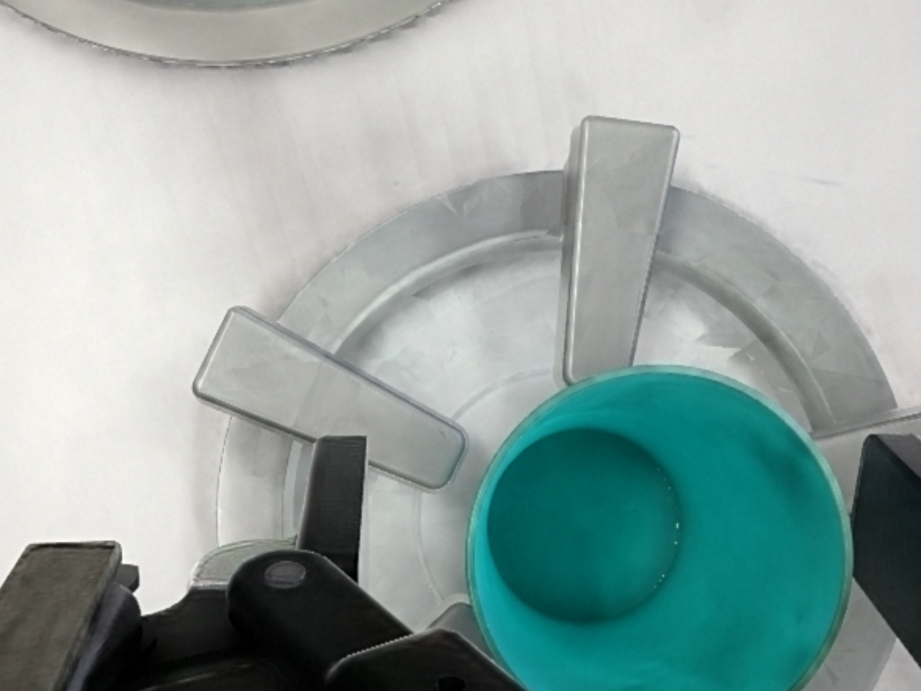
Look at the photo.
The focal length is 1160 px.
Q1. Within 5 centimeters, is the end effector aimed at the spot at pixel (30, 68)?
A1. No.

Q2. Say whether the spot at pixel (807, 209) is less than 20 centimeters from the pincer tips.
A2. Yes.

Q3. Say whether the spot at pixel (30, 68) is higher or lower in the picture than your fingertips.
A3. Higher.

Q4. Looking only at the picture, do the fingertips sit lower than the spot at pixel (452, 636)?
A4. No.

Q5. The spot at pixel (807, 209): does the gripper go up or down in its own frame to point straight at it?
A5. Up.

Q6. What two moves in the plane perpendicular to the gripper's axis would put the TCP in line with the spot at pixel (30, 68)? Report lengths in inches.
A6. Left 4.0 inches, up 1.9 inches.

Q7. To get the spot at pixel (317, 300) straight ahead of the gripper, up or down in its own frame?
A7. Up.

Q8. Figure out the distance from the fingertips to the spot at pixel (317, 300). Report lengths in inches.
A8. About 2.8 inches.

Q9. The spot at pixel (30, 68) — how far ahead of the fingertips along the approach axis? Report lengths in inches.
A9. About 3.3 inches.

